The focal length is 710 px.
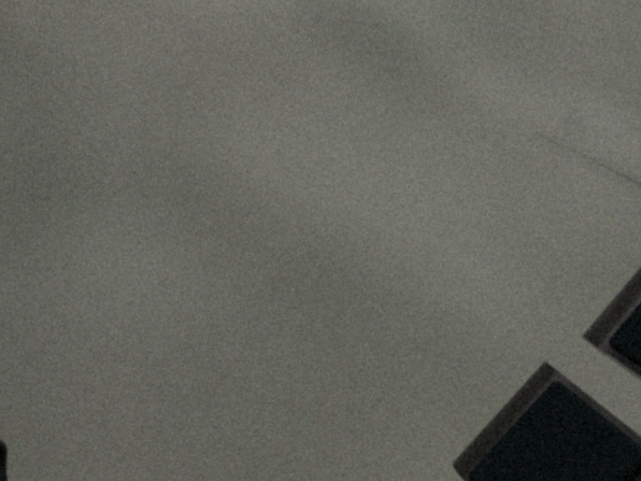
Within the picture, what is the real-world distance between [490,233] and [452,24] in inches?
8.62

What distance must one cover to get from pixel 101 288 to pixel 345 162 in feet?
0.603

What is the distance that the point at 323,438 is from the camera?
0.338 meters

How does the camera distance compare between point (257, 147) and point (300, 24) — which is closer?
point (257, 147)

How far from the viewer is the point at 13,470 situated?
0.914 ft

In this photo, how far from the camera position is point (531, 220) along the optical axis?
48.0 cm

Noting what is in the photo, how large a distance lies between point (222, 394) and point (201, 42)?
25.9 cm

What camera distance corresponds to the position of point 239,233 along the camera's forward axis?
1.290 feet

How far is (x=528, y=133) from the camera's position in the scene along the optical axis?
537 millimetres

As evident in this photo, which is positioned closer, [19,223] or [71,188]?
[19,223]

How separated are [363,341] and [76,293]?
5.84 inches

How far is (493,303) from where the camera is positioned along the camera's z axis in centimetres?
42.6

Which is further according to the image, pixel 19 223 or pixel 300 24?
pixel 300 24

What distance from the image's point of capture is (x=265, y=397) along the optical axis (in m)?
0.340

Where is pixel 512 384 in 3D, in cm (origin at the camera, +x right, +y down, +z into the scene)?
(9.7, 7.4, 39.6)

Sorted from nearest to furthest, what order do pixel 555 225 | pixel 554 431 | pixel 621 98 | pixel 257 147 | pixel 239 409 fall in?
1. pixel 554 431
2. pixel 239 409
3. pixel 257 147
4. pixel 555 225
5. pixel 621 98

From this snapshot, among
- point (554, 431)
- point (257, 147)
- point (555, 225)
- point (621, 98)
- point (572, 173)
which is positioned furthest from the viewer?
point (621, 98)

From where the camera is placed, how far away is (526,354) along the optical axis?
0.411 meters

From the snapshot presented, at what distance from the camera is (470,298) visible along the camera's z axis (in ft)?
1.385

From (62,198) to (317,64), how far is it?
0.222 meters

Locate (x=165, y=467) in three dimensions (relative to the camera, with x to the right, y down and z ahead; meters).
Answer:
(-0.066, 0.097, 0.303)

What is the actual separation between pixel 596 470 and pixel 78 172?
0.325 meters

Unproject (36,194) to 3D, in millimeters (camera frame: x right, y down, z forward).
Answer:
(-151, -24, 361)
